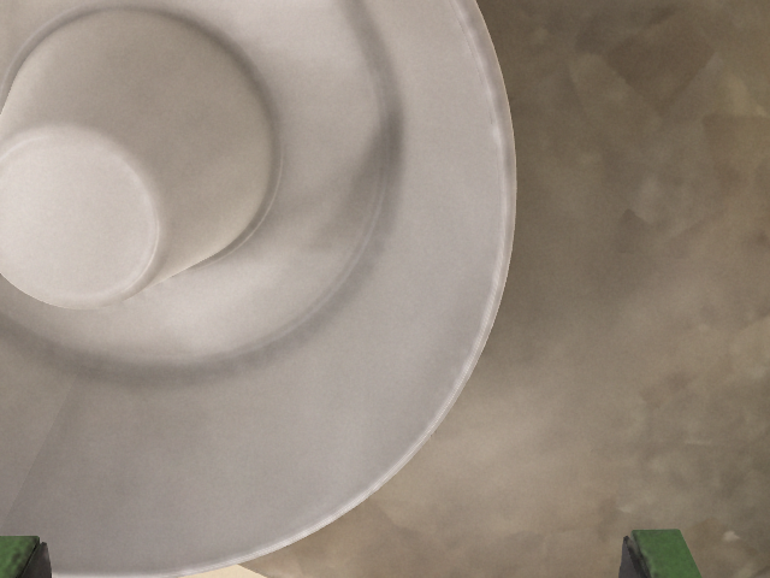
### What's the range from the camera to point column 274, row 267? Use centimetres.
26.8 centimetres

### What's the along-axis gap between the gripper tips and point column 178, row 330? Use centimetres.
12.5 centimetres

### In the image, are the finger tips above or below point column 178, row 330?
Below

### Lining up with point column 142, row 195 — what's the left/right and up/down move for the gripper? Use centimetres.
Left 4.2 centimetres, up 4.3 centimetres

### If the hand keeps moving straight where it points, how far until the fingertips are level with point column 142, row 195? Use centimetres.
5.7 centimetres

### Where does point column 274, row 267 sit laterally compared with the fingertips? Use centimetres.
Left 2.2 centimetres

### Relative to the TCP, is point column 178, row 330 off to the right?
No

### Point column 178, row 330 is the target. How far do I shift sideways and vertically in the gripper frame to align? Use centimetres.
Left 5.2 centimetres, down 2.0 centimetres

